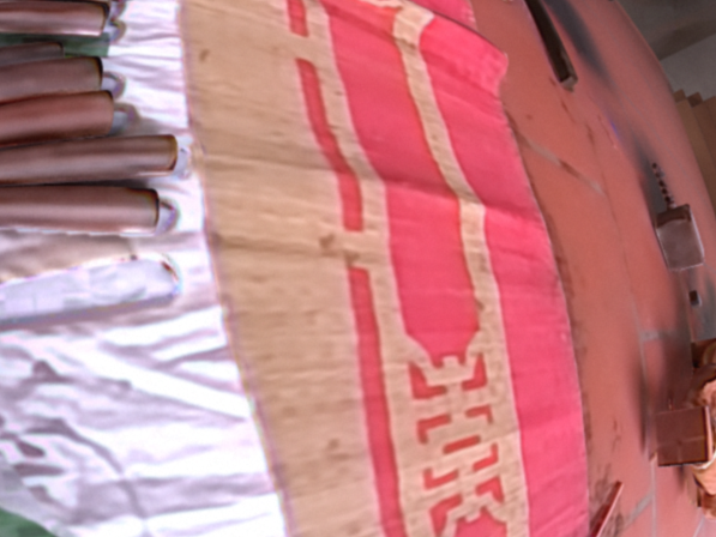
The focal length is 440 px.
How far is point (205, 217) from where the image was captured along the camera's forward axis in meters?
0.23

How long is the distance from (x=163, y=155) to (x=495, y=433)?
0.31 meters

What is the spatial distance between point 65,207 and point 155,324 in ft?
0.23

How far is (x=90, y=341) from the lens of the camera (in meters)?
0.17

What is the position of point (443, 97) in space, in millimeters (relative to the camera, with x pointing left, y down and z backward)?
(-85, -171, -416)

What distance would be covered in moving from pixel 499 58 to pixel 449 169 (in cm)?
20.9

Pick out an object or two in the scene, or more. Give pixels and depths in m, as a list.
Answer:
- chisel (84, 215): 0.171 m

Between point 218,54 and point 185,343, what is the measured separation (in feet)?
0.62

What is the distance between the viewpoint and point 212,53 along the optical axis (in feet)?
0.85

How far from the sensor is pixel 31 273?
0.16 metres

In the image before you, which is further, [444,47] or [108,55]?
[444,47]

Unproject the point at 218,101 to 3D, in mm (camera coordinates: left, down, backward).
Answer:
(86, -105, -253)

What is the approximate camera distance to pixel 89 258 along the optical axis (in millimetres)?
181

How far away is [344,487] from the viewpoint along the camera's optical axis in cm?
23.3

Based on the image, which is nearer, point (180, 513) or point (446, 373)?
point (180, 513)

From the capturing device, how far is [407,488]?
260mm

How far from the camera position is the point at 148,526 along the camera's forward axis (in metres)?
0.16

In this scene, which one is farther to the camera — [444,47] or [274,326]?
[444,47]
